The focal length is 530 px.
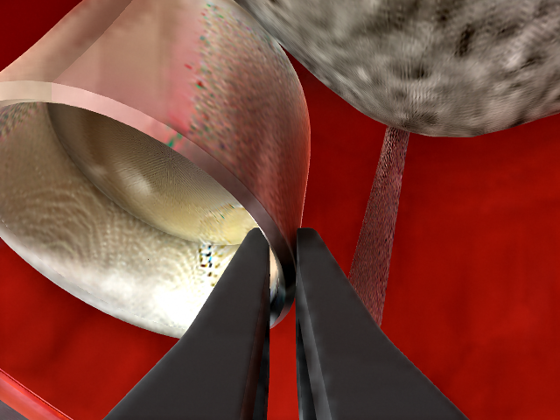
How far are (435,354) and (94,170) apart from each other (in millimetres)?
95

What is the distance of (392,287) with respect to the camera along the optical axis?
0.154 m

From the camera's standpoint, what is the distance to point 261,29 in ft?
0.303

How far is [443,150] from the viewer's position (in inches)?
6.07

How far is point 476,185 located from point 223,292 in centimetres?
10.9

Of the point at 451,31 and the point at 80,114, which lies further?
the point at 80,114

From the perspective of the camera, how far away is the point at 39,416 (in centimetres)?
12.9

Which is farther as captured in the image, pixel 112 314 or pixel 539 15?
pixel 112 314

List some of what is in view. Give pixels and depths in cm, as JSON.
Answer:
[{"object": "reddish-brown utensil", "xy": [378, 251], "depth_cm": 11.4}]

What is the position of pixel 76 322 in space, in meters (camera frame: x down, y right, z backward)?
(0.029, -0.052, -0.136)

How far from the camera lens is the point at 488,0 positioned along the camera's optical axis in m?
0.064

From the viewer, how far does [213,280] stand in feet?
0.373

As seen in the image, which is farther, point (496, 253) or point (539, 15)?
point (496, 253)

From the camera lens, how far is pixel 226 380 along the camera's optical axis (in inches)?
1.93

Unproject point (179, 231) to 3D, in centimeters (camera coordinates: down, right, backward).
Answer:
(0.5, -2.2, -11.8)

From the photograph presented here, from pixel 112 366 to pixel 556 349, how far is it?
0.107 metres

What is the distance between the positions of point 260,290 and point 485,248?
99 mm

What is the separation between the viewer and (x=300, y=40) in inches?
3.33
